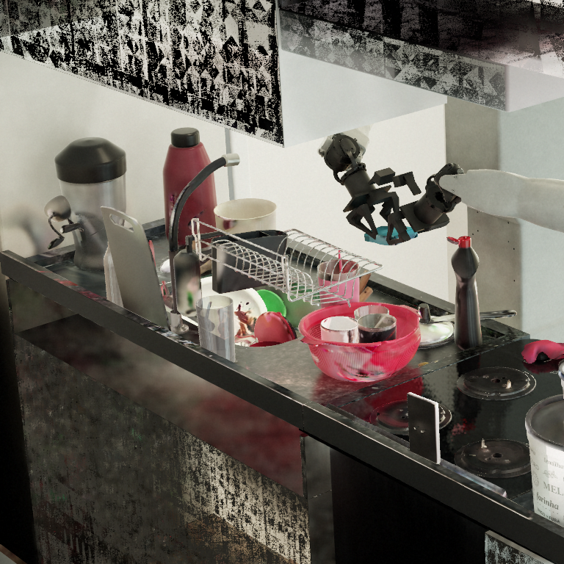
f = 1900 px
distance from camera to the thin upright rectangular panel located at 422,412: 3.44 meters
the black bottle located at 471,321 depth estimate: 4.07 meters
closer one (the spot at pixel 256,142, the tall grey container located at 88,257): the tall grey container located at 88,257
